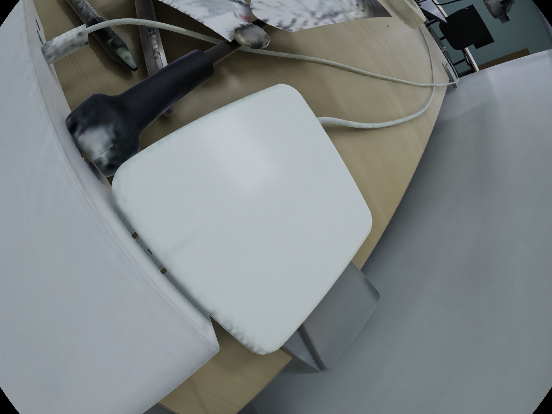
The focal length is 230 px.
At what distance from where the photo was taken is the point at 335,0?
0.291 ft

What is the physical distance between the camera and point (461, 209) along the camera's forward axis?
13.7 cm

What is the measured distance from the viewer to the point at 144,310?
0.112 ft

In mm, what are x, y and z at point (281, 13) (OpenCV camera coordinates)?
(3, -101, 88)

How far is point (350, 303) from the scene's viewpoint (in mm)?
119

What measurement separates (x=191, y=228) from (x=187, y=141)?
25 millimetres

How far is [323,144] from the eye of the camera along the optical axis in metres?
0.091

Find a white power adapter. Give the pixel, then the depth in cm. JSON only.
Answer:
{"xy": [233, 197], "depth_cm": 6.8}

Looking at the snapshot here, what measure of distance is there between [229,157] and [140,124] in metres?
0.032

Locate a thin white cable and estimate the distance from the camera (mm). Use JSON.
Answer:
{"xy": [81, 40], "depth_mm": 49}

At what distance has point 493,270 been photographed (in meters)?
0.084

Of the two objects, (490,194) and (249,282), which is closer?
(249,282)

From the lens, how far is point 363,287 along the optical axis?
12.5cm

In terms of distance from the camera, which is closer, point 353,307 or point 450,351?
point 450,351

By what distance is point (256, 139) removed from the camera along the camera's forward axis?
0.243 feet

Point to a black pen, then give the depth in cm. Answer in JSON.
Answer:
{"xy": [125, 59], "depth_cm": 7.3}

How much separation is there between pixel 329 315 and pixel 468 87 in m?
0.502

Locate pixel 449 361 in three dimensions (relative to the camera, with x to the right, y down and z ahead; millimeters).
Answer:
(83, 74, 68)
